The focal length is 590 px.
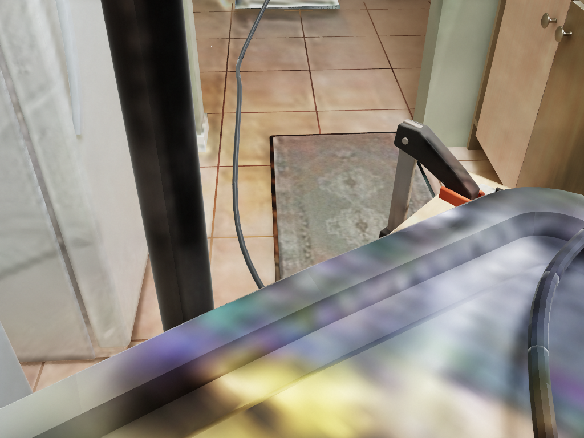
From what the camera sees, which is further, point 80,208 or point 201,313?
point 80,208

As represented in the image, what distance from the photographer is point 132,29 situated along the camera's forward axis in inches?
8.37

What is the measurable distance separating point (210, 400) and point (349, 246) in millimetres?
1413

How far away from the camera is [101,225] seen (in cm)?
106.7

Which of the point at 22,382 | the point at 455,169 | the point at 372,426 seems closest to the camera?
the point at 372,426

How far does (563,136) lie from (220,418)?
1.287 metres

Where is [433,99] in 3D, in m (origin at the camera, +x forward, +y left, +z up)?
(1.842, -0.444, 0.375)

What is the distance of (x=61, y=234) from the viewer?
105.4cm

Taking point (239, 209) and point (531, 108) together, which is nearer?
point (531, 108)

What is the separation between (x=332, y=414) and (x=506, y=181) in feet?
5.051

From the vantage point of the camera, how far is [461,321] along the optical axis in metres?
0.181

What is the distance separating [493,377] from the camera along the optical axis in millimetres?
166

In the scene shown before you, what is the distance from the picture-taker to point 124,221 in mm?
1236

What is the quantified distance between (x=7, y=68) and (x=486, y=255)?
83.7 cm

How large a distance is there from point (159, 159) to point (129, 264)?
1071mm

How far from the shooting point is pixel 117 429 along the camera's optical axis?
6.16 inches

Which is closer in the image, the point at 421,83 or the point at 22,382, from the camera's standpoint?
the point at 22,382

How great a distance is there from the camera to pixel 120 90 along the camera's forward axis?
23.4 centimetres

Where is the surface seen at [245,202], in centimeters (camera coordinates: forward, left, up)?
(172.0, 13.6, 4.8)

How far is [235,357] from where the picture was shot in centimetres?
17.0

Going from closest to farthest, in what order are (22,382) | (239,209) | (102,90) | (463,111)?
(22,382)
(102,90)
(239,209)
(463,111)

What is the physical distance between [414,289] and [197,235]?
12.3cm

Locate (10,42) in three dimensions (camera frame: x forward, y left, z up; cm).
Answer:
(82.2, 39.4, 24.7)
